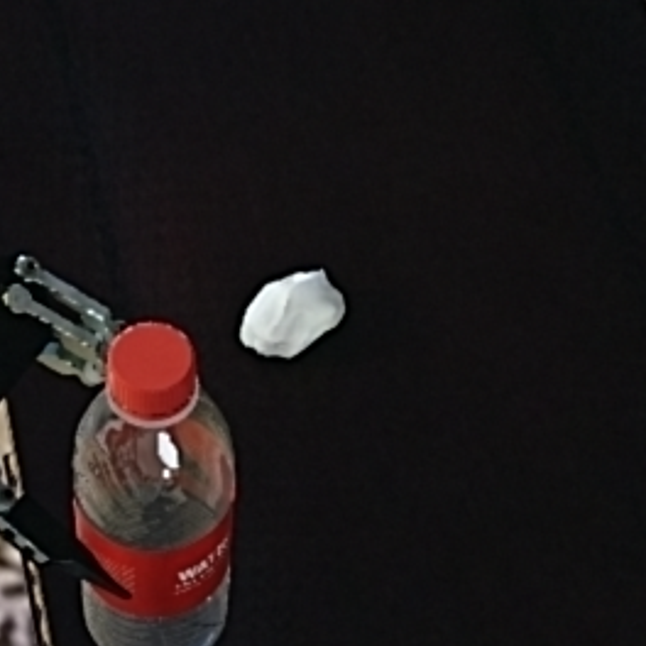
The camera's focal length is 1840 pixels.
Along the depth axis, the crumpled white paper @ column 285, row 324 lies beyond the clear plastic bottle @ column 126, row 468 by 38.5 centimeters.
From the look of it, point column 502, row 586 is 98.9 centimeters from the camera.
Between point column 143, row 573 and point column 480, row 209, the one closer to the camera is point column 143, row 573.
Looking at point column 581, row 118 and point column 25, row 605, the one further back is point column 25, row 605.
The distance of point column 480, row 209 from the crumpled white paper @ column 285, row 324 is about 16.9 centimeters.
